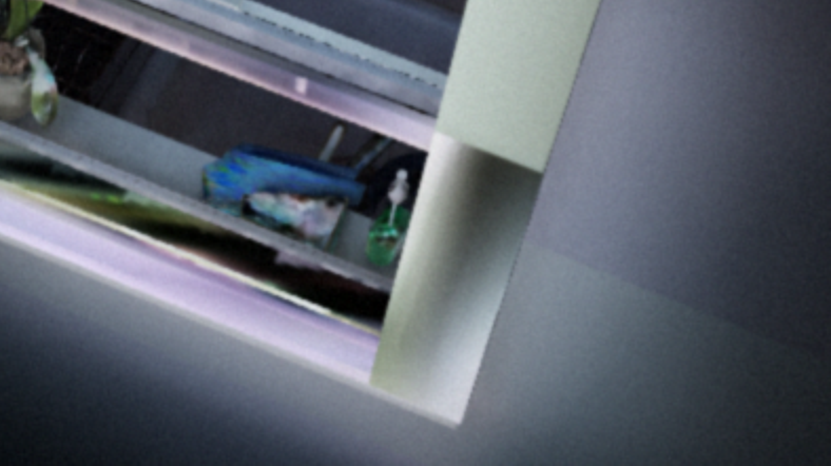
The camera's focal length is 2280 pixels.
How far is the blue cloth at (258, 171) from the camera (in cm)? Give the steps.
Real size ≈ 19.4 cm
Endpoints: (202, 169), (356, 176)
Size in the image = √((356 - 202)² + (176 - 169)²) = 154 px
Depth = focal length · real size / size in the image = 2280 · 19.4 / 154 = 287.2 cm
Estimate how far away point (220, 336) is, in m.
2.813
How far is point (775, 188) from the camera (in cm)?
217.1
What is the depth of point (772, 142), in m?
2.126
